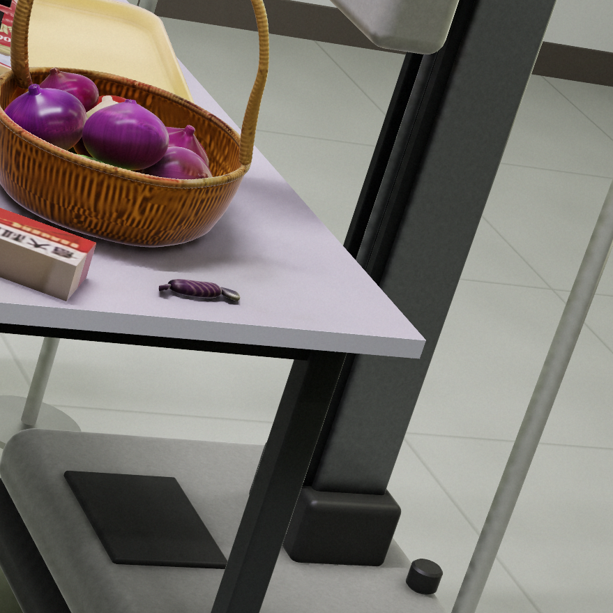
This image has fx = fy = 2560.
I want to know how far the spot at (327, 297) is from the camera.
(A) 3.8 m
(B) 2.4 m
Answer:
B
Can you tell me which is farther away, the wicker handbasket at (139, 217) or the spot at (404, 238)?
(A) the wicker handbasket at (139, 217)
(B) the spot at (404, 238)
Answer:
B
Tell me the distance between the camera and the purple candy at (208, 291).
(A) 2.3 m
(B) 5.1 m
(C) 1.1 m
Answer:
A
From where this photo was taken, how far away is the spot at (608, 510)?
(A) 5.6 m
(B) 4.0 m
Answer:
B
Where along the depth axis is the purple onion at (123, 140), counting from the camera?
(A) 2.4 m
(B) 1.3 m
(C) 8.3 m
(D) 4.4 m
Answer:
A
